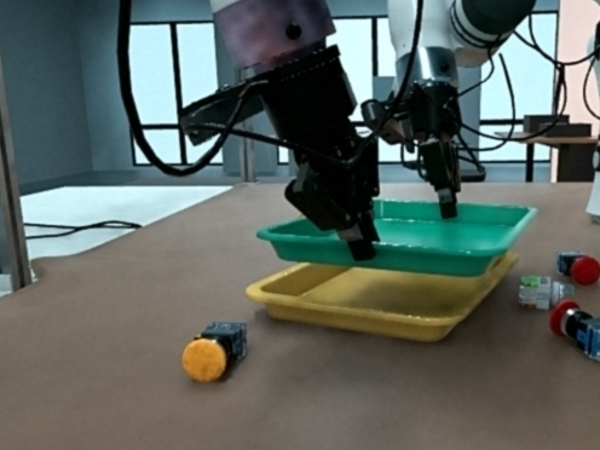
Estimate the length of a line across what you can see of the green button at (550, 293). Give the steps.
Physical size ~ 6.1 cm
Edges: (520, 291), (573, 295)
Size in pixels = sqrt((573 - 520)**2 + (295 - 291)**2) = 53 px
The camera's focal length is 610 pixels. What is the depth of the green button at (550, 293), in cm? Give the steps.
Distance = focal length * physical size / size in pixels = 610 * 6.1 / 53 = 70.2 cm
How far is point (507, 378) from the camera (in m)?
0.547
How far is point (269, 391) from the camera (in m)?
0.529
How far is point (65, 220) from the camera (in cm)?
143.1
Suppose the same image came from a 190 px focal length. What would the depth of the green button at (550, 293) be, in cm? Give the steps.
Distance = focal length * physical size / size in pixels = 190 * 6.1 / 53 = 21.9 cm
